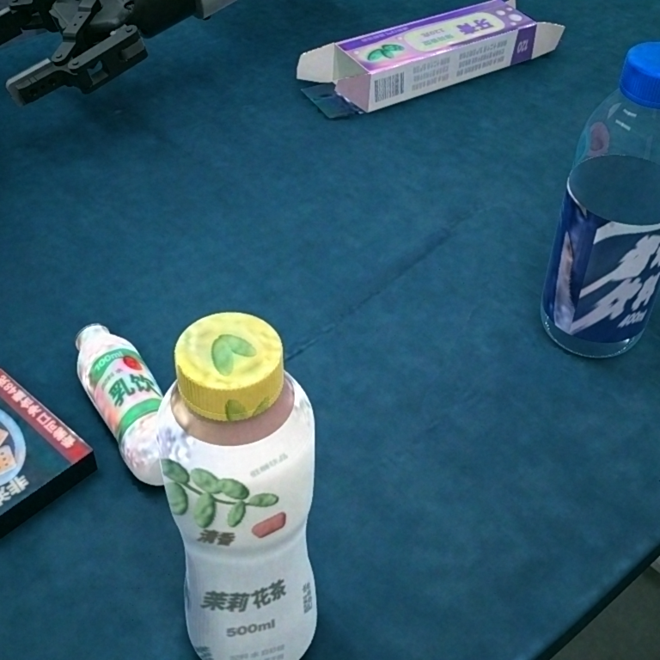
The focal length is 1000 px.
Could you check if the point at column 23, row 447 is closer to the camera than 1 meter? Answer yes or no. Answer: yes
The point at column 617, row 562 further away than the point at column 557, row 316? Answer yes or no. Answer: no
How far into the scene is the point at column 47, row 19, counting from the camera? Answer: roughly 0.800 meters
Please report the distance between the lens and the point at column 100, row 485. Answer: roughly 0.575 meters
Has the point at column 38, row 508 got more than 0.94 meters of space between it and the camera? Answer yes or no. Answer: no
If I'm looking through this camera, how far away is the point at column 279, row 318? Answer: roughly 0.675 meters
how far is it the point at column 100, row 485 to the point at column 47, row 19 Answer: roughly 0.418 meters
